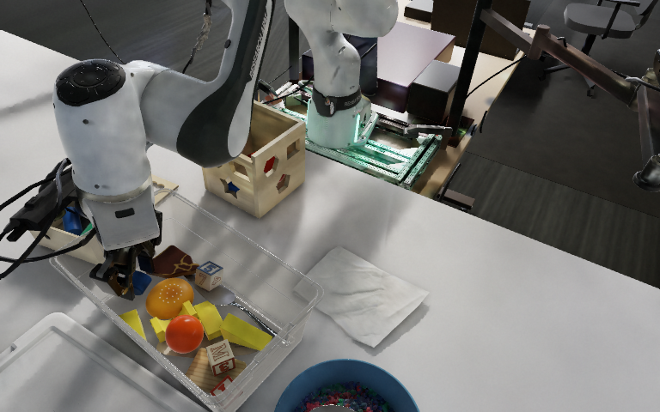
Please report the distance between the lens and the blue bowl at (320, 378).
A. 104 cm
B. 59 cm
B. 59 cm
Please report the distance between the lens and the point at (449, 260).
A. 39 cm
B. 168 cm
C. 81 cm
C. 81 cm
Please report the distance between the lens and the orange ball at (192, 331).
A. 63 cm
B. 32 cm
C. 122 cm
A. 63 cm
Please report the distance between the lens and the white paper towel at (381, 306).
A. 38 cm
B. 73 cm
B. 73 cm
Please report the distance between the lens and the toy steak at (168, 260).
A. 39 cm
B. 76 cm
B. 76 cm
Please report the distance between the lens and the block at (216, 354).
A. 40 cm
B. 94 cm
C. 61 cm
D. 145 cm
C. 61 cm
